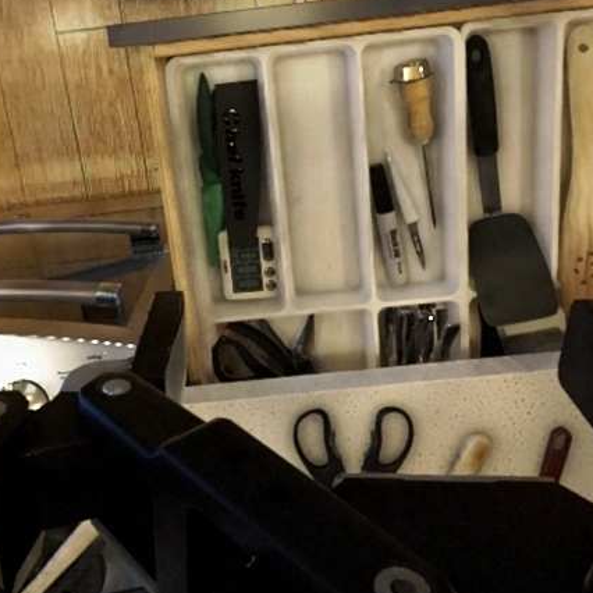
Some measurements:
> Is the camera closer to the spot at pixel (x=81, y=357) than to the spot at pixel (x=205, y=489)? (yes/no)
No.
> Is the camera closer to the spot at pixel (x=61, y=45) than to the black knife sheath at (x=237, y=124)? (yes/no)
No.
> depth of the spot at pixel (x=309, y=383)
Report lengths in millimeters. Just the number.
692
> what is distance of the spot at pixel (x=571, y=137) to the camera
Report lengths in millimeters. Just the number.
738
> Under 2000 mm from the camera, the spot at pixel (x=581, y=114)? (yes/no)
Yes.
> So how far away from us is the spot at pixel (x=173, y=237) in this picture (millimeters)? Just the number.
688
